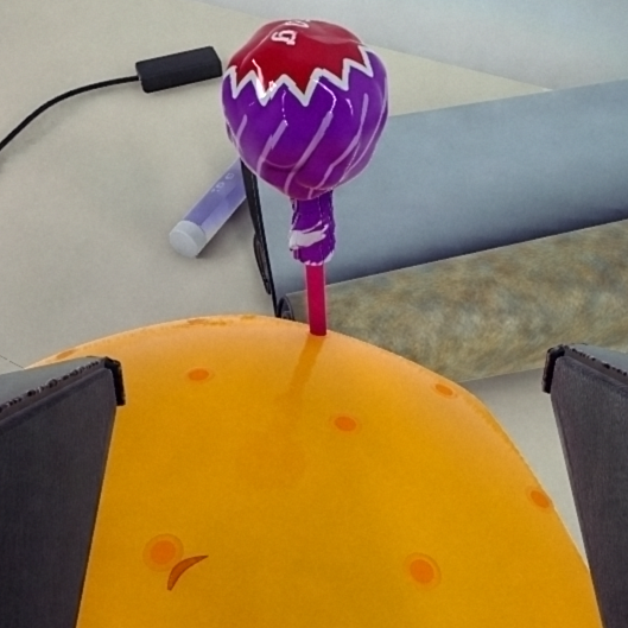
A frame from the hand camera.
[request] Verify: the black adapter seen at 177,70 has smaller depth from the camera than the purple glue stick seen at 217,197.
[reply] nope
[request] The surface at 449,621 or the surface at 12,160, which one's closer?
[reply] the surface at 449,621
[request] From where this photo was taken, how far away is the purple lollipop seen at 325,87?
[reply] 114 mm
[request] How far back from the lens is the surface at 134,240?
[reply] 495 mm
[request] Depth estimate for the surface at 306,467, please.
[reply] 126 mm
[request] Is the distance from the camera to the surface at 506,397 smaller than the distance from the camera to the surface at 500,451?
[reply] nope
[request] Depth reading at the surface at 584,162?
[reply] 424 mm
